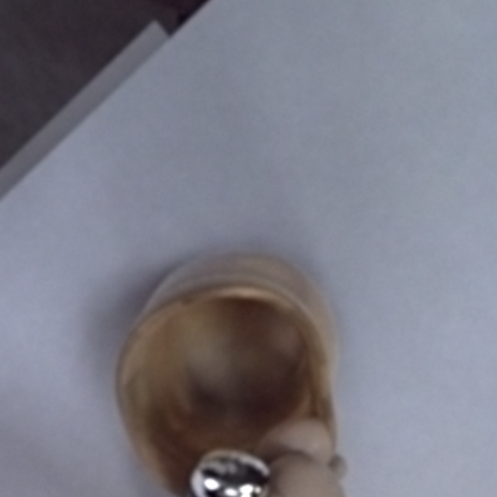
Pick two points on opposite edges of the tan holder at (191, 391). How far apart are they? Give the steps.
True size ≈ 6.5 cm
Edges: (121, 419), (333, 403)
Apparent size = √((333 − 121)² + (419 − 403)²) = 213 px
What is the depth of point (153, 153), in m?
0.190
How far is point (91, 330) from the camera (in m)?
0.217
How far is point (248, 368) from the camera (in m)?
0.208
